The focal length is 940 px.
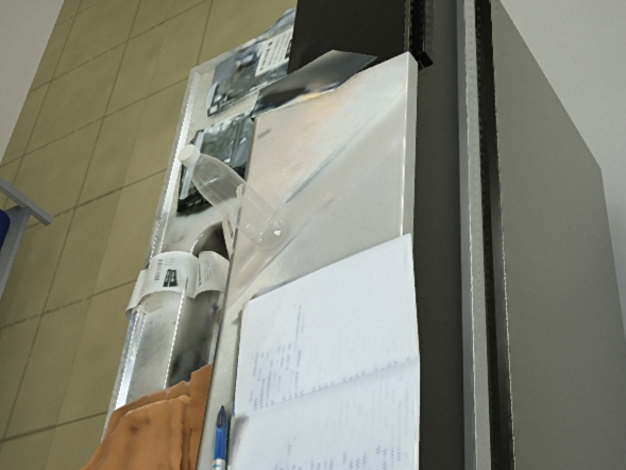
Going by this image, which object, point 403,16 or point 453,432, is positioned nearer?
point 453,432

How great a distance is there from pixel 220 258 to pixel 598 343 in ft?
2.760

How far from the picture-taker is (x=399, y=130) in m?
1.460

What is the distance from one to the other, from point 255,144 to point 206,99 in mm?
708

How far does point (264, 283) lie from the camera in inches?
56.53

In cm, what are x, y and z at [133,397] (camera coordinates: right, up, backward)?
(-35.0, -31.6, -183.6)

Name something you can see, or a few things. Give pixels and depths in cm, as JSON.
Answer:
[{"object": "open white notebook", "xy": [364, 365], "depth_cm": 121.4}, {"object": "clear plastic bottle", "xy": [213, 175], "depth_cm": 136.1}]

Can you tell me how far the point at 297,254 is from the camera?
1430 mm

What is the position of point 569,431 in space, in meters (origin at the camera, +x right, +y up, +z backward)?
(0.463, -0.354, -1.691)

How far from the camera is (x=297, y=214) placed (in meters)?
1.486

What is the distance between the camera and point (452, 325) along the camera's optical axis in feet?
4.701

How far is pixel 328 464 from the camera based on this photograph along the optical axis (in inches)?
45.51

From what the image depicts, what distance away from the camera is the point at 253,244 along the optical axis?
4.942 ft

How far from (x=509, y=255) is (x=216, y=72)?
1.008 meters

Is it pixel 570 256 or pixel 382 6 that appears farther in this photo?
pixel 570 256

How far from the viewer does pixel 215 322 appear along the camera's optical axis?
197.1 cm

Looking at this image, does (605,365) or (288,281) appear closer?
(288,281)

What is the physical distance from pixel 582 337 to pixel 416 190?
27.00 inches
